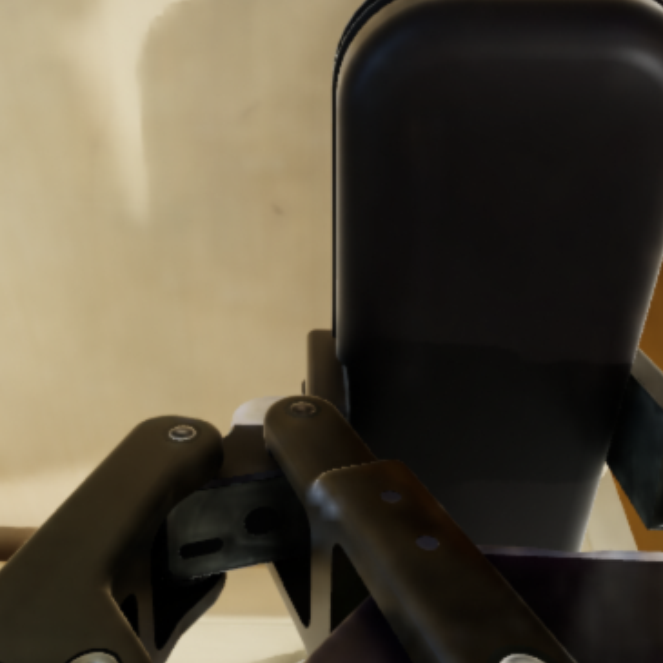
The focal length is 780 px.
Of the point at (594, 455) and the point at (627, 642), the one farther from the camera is the point at (594, 455).
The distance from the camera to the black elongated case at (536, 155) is 11.5 centimetres.
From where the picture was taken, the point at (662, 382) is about 14.3 centimetres away.
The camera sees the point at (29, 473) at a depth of 28.3 centimetres.
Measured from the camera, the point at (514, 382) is 14.1 centimetres away.
